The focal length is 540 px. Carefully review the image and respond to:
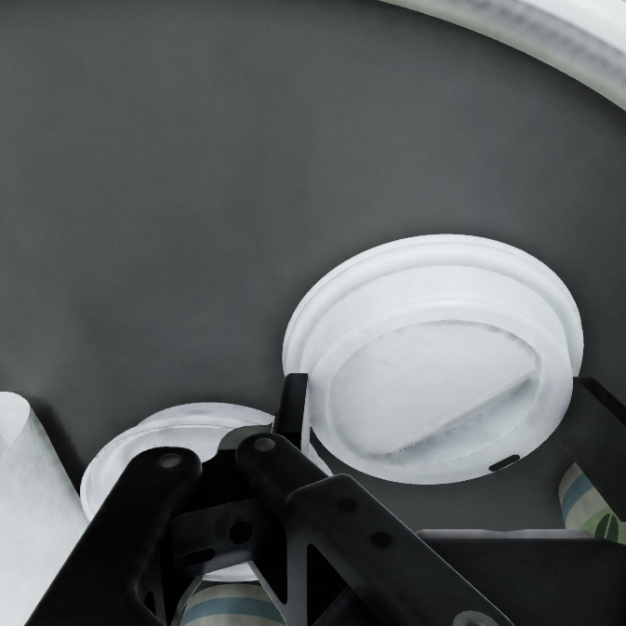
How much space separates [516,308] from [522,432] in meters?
0.045

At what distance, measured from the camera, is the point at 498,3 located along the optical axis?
0.105 m

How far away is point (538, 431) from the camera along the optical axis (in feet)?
0.522

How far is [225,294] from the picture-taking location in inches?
6.18

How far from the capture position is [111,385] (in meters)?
0.181

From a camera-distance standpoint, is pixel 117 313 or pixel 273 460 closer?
pixel 273 460

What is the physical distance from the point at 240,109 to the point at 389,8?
39 millimetres

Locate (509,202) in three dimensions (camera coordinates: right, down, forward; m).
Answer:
(0.050, -0.028, 0.136)

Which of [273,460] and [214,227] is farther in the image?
[214,227]

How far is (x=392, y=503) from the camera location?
216 mm

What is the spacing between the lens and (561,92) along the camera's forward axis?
11.9cm

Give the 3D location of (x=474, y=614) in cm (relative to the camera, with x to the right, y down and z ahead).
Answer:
(2.0, 3.7, 6.8)

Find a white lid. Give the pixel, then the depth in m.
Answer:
(439, 389), 0.154 m

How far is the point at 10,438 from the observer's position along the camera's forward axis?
7.81 inches

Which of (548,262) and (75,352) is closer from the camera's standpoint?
(548,262)

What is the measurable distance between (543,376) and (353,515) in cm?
8.4

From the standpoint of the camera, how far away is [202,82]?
0.121 m

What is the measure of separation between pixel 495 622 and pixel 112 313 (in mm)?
132
